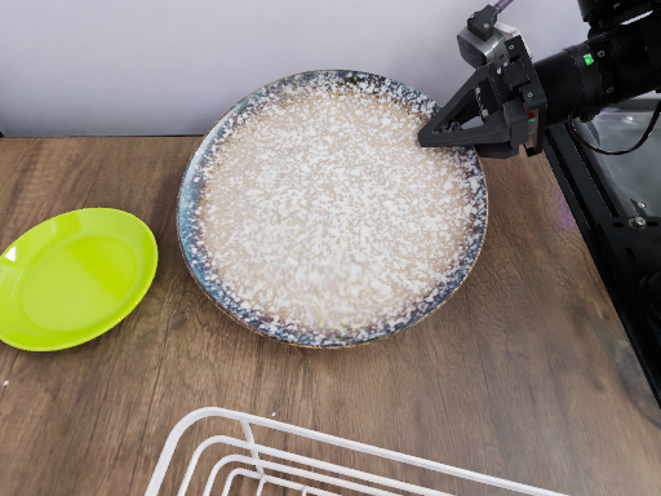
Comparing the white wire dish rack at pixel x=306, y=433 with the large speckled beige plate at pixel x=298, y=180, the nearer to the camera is the white wire dish rack.
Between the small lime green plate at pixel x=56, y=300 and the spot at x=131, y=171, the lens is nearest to the small lime green plate at pixel x=56, y=300.
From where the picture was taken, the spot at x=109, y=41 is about 0.480 metres away.
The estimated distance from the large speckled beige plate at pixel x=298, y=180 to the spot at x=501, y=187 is 0.236 metres.
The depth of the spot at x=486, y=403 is 0.334 metres.
